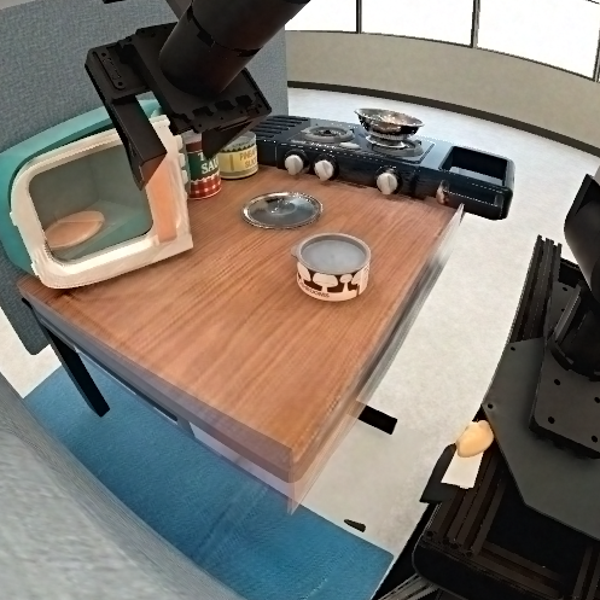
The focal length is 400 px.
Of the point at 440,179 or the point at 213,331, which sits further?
the point at 440,179

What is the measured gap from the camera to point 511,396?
280 millimetres

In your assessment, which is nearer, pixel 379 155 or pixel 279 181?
pixel 379 155

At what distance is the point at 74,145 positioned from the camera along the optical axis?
0.287m

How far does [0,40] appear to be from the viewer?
0.273 meters

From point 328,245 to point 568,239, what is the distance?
0.213 meters

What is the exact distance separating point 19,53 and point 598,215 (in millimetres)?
556

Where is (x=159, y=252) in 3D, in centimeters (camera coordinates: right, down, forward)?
(-14.3, -4.9, 38.9)

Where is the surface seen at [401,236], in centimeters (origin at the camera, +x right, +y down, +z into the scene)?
(11.4, -7.2, 43.4)

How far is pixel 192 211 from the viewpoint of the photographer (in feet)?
1.603

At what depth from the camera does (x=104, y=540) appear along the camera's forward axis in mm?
135

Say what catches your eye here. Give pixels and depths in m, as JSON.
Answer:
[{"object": "silver lid", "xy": [300, 207], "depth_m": 0.480}, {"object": "black toy stove", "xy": [427, 156], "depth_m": 0.527}, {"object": "mushroom can", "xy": [332, 284], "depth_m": 0.335}, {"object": "silver colander", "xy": [406, 127], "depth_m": 0.479}]

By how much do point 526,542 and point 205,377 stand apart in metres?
0.286

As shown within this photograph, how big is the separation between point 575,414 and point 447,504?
4.72 inches

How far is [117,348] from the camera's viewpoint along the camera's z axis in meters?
0.308

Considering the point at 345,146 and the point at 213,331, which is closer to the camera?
the point at 213,331

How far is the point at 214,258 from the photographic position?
0.404 metres

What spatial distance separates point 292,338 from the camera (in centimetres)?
31.5
